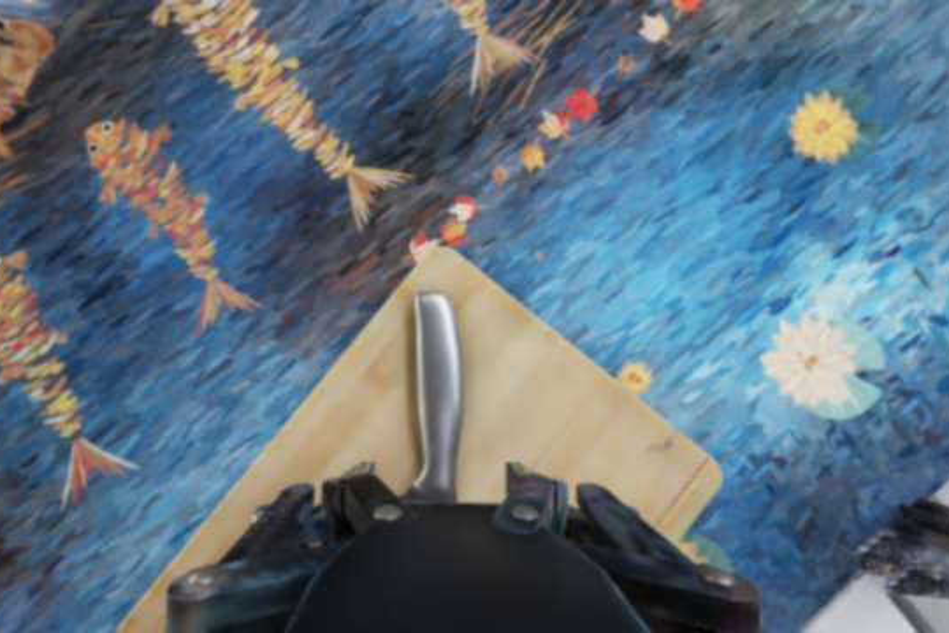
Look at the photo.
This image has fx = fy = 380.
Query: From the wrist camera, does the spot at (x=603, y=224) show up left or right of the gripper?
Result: right
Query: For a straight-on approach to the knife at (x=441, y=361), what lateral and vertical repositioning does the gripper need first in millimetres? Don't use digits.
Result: right: three millimetres, then up: fifty-four millimetres
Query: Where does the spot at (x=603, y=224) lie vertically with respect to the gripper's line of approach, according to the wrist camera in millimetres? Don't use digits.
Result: up: one hundred forty-six millimetres
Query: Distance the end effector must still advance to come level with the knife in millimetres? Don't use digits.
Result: thirty-seven millimetres
